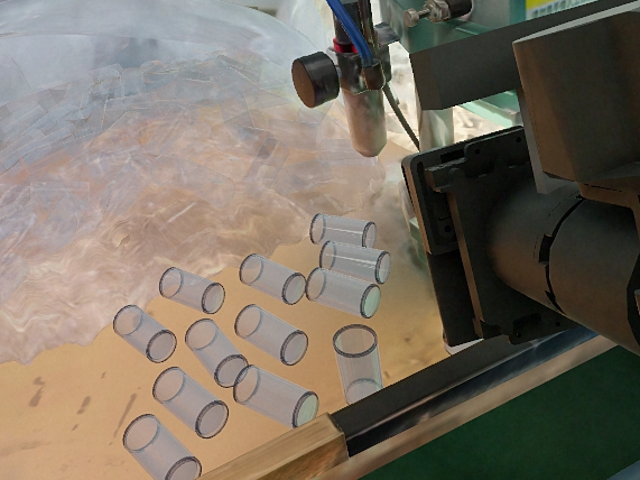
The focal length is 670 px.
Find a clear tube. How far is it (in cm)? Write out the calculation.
Pixel: (325, 283)
Endpoints: (306, 280), (378, 303)
Size in the image = sqrt((378 - 306)^2 + (303 - 280)^2) = 76 px
True size ≈ 6.2 cm
Distance = focal length * true size / size in the image = 670 * 6.2 / 76 = 54.7 cm
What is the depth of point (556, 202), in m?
0.265
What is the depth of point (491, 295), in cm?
31.4
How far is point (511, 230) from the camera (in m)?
0.285
